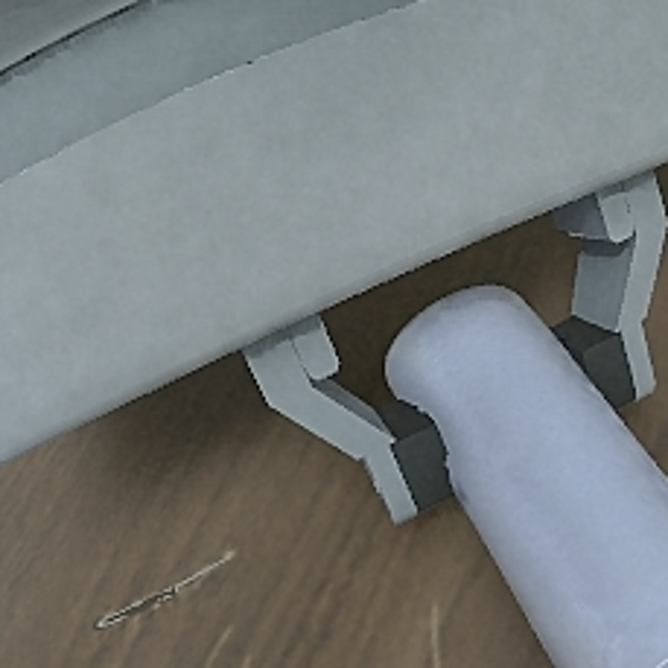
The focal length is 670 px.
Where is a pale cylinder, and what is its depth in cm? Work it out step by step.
Location: (494, 363)
Opposite edges: (481, 538), (632, 437)
Size in the image = √((632 - 481)² + (538 - 437)²) = 182 px
Actual size ≈ 3.2 cm
Depth = focal length × actual size / size in the image = 670 × 3.2 / 182 = 11.8 cm
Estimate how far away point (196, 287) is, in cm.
9.5
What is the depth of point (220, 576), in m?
0.141
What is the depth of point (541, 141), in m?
0.100
